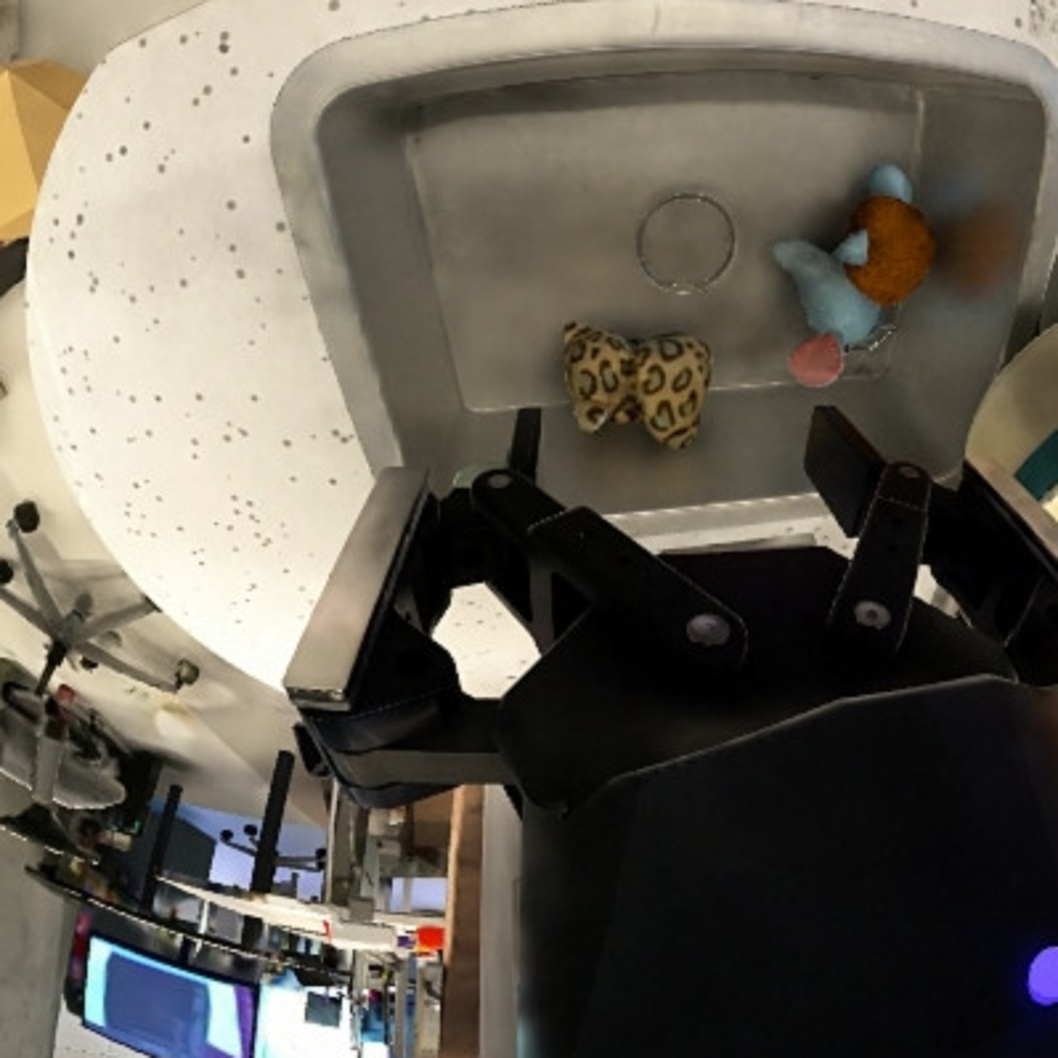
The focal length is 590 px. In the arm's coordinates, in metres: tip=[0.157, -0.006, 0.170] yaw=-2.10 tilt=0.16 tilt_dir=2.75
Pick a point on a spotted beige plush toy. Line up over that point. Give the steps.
Spotted beige plush toy: pixel (677, 377)
Going straight down, the gripper lands at: (638, 301)
Offset right in the picture ~ 0.011 m
Offset up in the picture ~ -0.015 m
Picture right, in the arm's axes = (cos(yaw), sin(yaw)) = (cos(-2.10), sin(-2.10)) = (-0.505, -0.863)
Picture up, in the arm's axes = (-sin(yaw), cos(yaw)) = (0.863, -0.505)
Move = offset right * picture right + offset up * picture up = 0.011 * (-0.505, -0.863) + (-0.015) * (0.863, -0.505) = (-0.018, -0.002) m
Target = tip + move = (0.157, -0.006) + (-0.018, -0.002) = (0.139, -0.008) m
Length of the move = sqrt((-0.018)**2 + (-0.002)**2) = 0.018 m
Lined up before the move (within 0.02 m)? 0.018 < 0.02, so yes
